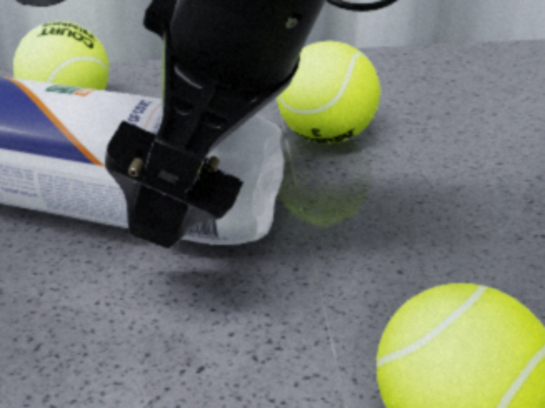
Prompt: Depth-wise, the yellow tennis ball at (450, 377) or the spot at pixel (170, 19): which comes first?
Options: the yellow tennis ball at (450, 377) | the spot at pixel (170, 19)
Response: the yellow tennis ball at (450, 377)

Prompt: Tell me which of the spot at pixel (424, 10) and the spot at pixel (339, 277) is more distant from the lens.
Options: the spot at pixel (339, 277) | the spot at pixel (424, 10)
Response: the spot at pixel (424, 10)

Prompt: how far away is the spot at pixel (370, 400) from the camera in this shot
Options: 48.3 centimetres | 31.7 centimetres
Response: 31.7 centimetres

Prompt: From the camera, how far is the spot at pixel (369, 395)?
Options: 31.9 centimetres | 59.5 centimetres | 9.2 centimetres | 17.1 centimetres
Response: 31.9 centimetres

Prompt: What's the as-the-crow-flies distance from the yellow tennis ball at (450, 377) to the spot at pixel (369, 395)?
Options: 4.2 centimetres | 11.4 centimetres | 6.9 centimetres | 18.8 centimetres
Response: 6.9 centimetres

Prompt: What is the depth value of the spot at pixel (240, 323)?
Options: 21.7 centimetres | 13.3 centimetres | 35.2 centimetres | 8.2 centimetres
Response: 35.2 centimetres

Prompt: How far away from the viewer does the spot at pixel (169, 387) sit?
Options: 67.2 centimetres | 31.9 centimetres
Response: 31.9 centimetres

